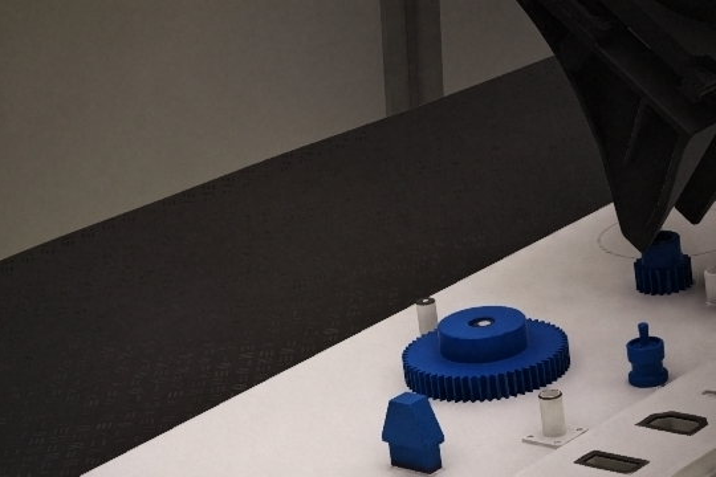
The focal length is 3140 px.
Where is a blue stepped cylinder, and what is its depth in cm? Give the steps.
Position in the image: (653, 349)
Endpoints: (644, 322), (649, 387)
Size in pixels = sqrt((649 - 644)^2 + (387 - 322)^2) = 65 px
Actual size ≈ 2.4 cm
Distance = focal length * actual size / size in pixels = 3140 * 2.4 / 65 = 115.9 cm
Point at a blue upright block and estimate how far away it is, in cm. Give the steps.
Position in the image: (410, 415)
Endpoints: (411, 470), (415, 393)
Size in pixels = sqrt((415 - 411)^2 + (470 - 393)^2) = 77 px
Actual size ≈ 2.7 cm
Distance = focal length * actual size / size in pixels = 3140 * 2.7 / 77 = 110.1 cm
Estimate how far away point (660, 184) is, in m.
1.200
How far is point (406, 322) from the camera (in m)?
1.240
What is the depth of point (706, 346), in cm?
117.1
